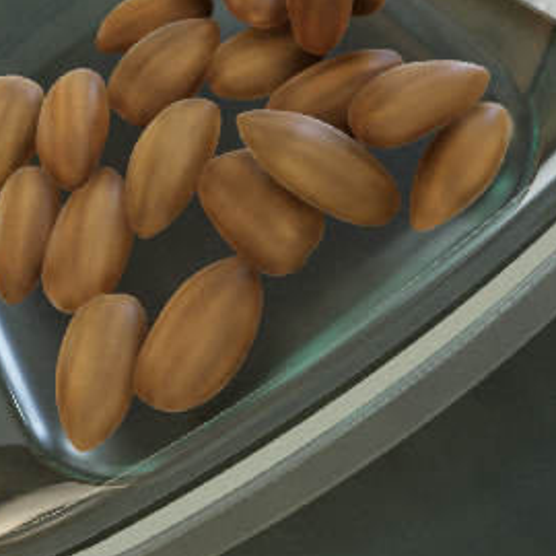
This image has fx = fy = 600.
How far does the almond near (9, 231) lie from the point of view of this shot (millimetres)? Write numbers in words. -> Sixty-nine millimetres
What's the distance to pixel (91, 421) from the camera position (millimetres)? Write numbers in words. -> Fifty-nine millimetres
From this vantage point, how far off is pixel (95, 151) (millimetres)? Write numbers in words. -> Seventy-two millimetres
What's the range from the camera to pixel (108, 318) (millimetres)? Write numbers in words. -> Sixty-three millimetres
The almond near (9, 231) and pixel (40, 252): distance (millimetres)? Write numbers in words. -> Five millimetres
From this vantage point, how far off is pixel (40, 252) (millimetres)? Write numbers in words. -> Sixty-eight millimetres
